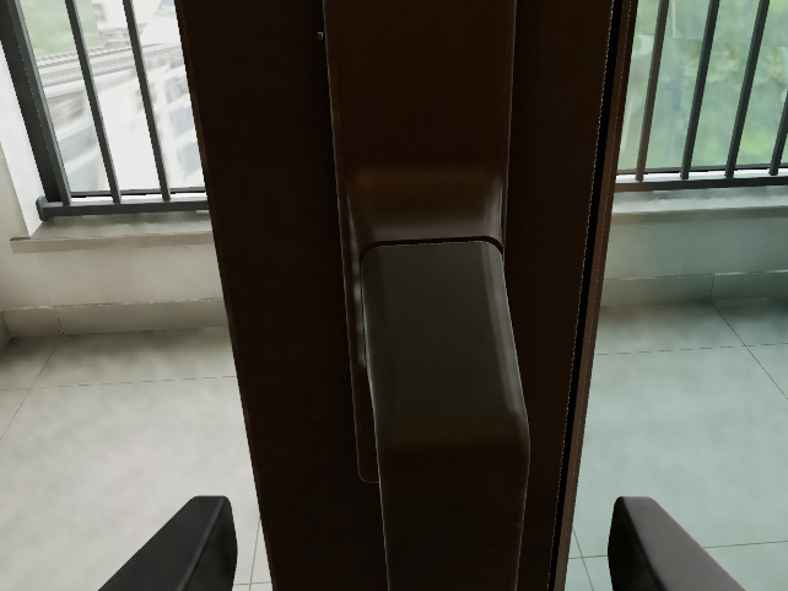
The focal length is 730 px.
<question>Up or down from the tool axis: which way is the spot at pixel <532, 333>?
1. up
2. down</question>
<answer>2. down</answer>
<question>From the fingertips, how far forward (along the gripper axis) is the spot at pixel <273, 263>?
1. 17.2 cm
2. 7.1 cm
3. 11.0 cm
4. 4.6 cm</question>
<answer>2. 7.1 cm</answer>
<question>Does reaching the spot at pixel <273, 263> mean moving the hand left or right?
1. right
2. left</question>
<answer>2. left</answer>
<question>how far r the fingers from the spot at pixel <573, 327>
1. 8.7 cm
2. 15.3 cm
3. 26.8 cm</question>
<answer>1. 8.7 cm</answer>
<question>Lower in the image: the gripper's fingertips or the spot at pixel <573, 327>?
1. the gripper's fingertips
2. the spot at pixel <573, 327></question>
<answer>1. the gripper's fingertips</answer>
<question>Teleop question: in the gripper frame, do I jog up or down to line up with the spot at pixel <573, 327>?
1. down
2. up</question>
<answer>1. down</answer>
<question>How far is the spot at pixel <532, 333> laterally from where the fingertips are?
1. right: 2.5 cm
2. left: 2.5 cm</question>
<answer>1. right: 2.5 cm</answer>
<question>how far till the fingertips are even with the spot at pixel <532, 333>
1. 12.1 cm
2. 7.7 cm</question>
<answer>2. 7.7 cm</answer>
